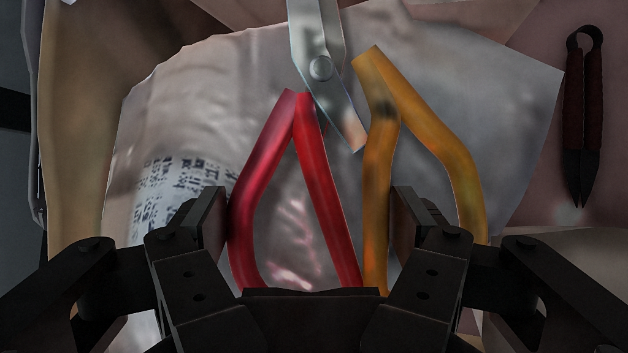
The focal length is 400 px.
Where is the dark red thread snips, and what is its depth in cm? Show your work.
Position in the image: (579, 88)
Opposite edges: (582, 25), (582, 208)
Apparent size = 208 - 25 = 183 px
Real size ≈ 10.7 cm
Distance from the camera = focal length * real size / apparent size = 400 * 10.7 / 183 = 23.4 cm
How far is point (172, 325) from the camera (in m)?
0.07
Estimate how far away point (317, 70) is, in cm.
15.2
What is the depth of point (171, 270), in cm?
8.6
